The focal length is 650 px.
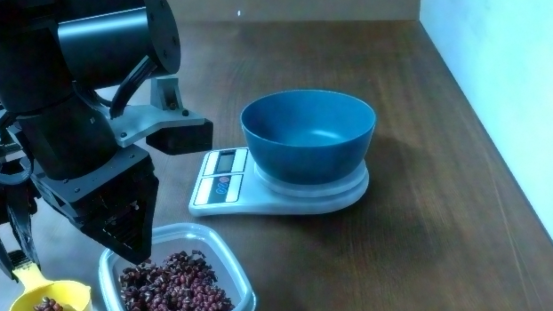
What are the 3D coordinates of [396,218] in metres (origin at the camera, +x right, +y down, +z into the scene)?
(0.147, 0.077, 0.783)

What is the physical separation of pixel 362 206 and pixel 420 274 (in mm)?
148

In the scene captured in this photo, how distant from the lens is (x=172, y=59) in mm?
434

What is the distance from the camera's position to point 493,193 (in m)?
0.828

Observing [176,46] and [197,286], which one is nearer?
[176,46]

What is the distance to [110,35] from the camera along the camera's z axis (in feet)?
1.337

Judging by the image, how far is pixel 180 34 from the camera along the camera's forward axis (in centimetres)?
145.5

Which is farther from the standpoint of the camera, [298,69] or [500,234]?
[298,69]

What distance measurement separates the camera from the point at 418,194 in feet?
2.728

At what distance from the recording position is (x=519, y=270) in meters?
0.684

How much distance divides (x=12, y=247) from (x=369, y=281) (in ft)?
1.338

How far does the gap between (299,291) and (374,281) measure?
0.082 meters

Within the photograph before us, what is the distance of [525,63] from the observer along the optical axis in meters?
0.823

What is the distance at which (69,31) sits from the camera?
1.355 ft

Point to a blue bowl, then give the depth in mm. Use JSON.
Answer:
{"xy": [282, 139], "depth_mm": 880}

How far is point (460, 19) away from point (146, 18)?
2.818 feet

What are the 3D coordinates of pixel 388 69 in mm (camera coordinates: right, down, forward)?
(215, -162, 1235)

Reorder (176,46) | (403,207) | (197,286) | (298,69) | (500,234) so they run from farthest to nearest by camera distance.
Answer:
(298,69)
(403,207)
(500,234)
(197,286)
(176,46)
